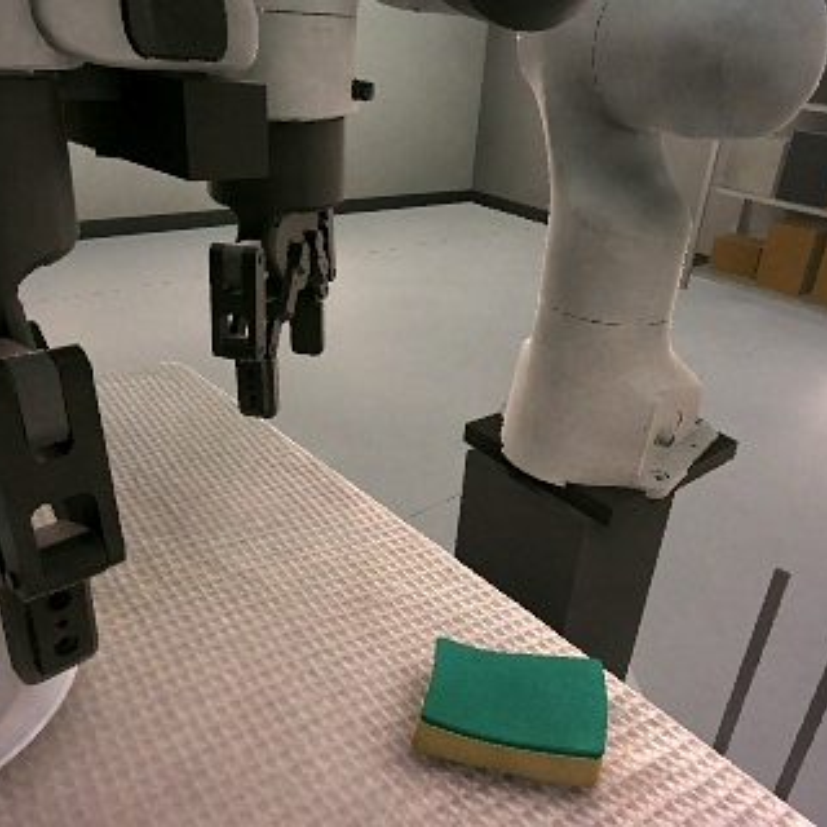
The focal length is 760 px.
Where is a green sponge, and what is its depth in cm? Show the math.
Location: (528, 722)
Edges: (423, 696), (606, 726)
Span in the image = √((606 − 423)² + (726 − 696)²) = 185 px
True span ≈ 9.5 cm
Distance from the camera = focal length × true span / span in the image = 760 × 9.5 / 185 = 39.0 cm
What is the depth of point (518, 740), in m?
0.379
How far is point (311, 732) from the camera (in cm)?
40.1
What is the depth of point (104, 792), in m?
0.359
